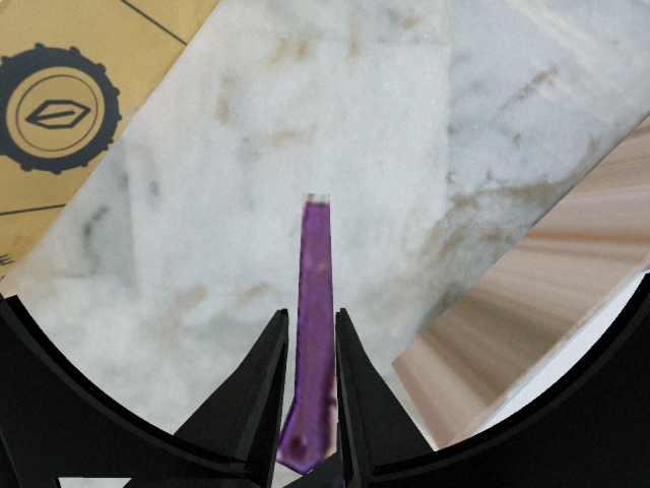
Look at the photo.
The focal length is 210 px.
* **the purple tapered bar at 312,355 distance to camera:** 10.1 cm
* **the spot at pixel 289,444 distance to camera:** 9.8 cm
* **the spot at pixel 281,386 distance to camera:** 9.1 cm
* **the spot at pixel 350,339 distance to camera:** 8.2 cm
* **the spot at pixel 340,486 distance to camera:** 14.8 cm
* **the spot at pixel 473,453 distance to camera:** 1.2 cm
